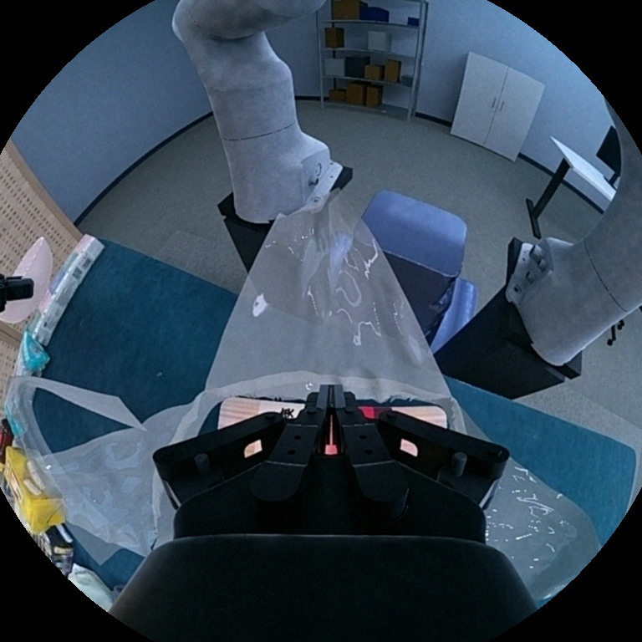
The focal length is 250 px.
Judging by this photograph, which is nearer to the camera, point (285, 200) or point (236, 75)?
point (236, 75)

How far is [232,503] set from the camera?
0.051m

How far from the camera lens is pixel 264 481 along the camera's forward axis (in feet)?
0.168

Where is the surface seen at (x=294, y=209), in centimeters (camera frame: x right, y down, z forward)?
(-4.0, -17.1, 35.5)

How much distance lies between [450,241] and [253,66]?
364 millimetres

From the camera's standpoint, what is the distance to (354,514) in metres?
0.047

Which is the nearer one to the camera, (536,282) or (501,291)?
(536,282)

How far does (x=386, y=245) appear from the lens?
334mm

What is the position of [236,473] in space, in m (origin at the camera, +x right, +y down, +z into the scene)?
(-0.033, 0.060, 0.082)

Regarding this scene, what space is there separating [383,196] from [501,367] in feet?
1.146

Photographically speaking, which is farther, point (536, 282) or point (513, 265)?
point (513, 265)

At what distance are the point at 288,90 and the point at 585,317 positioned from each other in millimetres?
445

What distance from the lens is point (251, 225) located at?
1.281ft

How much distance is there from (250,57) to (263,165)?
15.7 centimetres

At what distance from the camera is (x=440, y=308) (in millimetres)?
381

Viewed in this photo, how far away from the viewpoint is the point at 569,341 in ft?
0.668

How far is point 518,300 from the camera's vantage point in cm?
27.6

